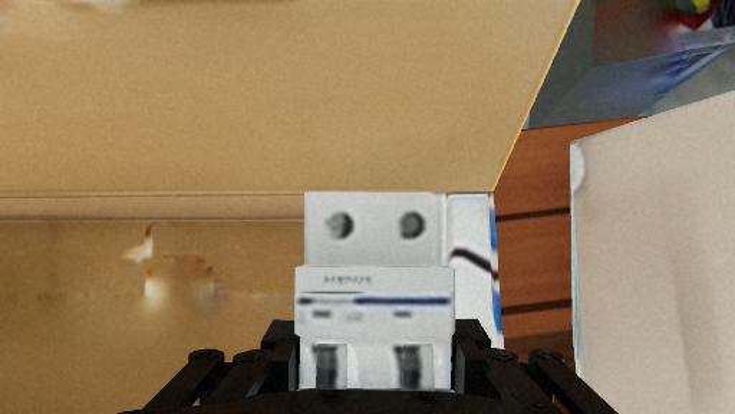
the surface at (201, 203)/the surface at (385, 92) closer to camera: surface at (385, 92)
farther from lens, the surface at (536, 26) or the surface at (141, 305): surface at (141, 305)
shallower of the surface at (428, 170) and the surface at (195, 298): surface at (428, 170)
